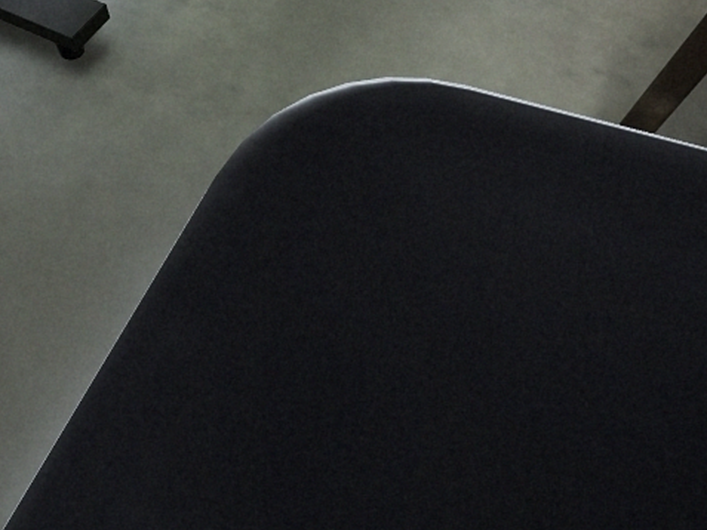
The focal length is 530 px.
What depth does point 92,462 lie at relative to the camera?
10.7 centimetres

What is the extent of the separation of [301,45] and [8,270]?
48.7 cm

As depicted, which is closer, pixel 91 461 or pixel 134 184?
pixel 91 461

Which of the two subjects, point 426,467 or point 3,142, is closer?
point 426,467

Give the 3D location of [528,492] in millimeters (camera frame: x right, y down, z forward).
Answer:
(35, 45, 110)

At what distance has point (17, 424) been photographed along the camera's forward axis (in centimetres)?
50.6

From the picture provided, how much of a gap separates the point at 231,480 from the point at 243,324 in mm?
31

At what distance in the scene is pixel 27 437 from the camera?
50.3cm

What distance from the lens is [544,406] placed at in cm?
11.9

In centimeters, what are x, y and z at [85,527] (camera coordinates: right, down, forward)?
(-4.9, 4.7, 10.0)

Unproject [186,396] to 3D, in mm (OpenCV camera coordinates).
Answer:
(-34, 26, 111)

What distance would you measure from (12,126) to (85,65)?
0.127 meters

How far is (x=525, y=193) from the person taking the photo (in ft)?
0.470

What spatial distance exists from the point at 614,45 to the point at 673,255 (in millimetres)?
892

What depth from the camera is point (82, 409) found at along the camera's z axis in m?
0.117

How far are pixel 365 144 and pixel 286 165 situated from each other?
0.074 feet

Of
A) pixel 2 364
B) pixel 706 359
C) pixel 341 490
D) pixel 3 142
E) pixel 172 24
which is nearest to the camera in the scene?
pixel 341 490

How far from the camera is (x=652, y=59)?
2.843 feet

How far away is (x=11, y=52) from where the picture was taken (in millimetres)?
690

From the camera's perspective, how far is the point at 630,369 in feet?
0.411

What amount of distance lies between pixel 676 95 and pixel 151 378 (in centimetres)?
66.1

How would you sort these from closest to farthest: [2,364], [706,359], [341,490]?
[341,490] < [706,359] < [2,364]
